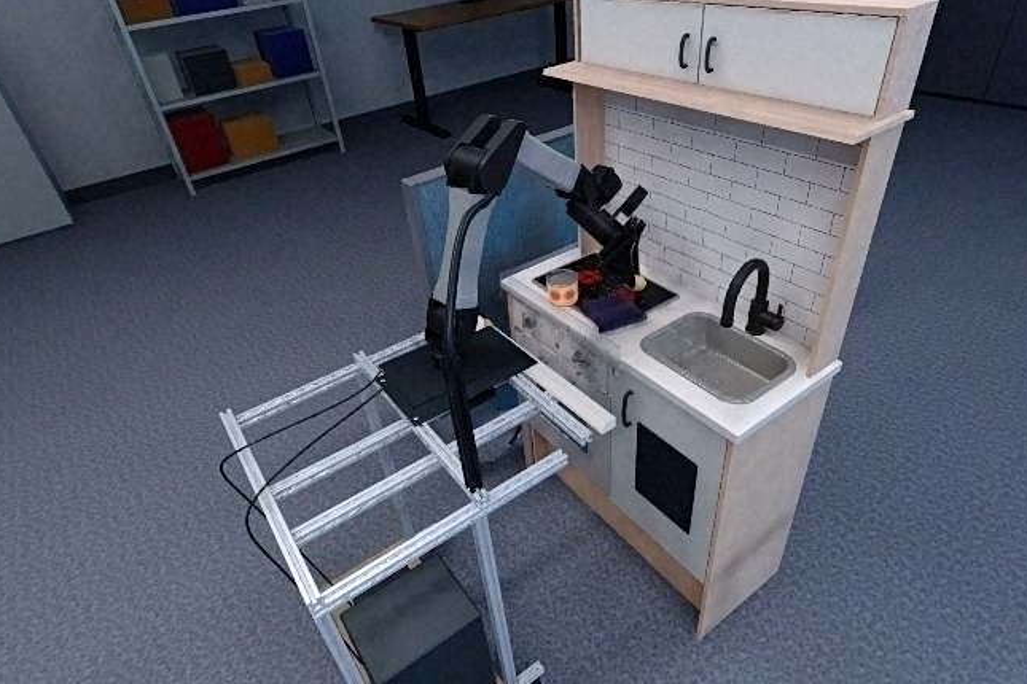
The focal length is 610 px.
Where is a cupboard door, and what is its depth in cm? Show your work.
Location: (792, 72)
Endpoints: (700, 51), (886, 66)
Apparent size = √((886 − 700)² + (66 − 51)²) = 187 px
True size ≈ 26.8 cm
Distance from the camera = focal length × true size / apparent size = 610 × 26.8 / 187 = 87.4 cm
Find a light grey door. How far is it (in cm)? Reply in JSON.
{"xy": [645, 465], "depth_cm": 119.1}
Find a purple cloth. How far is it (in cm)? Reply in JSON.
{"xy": [599, 310], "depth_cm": 121.9}
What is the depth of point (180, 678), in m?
1.338
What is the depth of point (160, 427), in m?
2.030
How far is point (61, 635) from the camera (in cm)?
144.7
